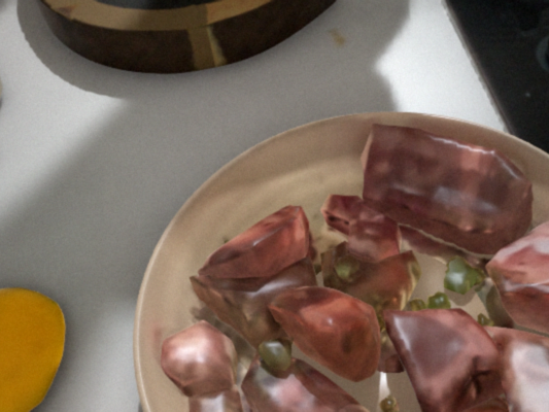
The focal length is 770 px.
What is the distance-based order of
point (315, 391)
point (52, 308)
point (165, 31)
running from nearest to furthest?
point (315, 391)
point (52, 308)
point (165, 31)

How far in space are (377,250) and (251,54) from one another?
7.72 inches

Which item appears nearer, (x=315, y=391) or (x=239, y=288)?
(x=315, y=391)

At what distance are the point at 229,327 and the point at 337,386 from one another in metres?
0.070

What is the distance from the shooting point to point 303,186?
0.451 m

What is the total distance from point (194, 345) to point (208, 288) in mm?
30

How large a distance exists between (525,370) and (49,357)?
242 millimetres

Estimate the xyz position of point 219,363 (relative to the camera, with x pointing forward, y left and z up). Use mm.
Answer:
(379, 27, -77)

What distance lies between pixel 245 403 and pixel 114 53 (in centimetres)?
27.1

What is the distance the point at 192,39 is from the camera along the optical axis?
1.684ft

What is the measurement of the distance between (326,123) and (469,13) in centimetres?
16.6

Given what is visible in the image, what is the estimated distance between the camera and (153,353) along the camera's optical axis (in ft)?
1.240

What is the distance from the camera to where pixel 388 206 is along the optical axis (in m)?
0.428

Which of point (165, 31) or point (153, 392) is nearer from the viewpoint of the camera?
point (153, 392)

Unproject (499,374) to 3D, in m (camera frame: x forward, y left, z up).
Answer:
(0.362, -0.106, -0.079)

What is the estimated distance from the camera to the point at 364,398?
1.240 ft

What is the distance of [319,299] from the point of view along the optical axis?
0.364 metres

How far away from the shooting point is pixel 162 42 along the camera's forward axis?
0.516 m

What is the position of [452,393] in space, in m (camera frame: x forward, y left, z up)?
(0.352, -0.082, -0.086)

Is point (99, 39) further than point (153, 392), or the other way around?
point (99, 39)

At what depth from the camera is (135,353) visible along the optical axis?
1.218ft

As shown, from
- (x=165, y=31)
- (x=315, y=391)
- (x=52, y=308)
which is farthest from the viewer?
(x=165, y=31)

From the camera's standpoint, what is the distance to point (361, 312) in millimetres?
360
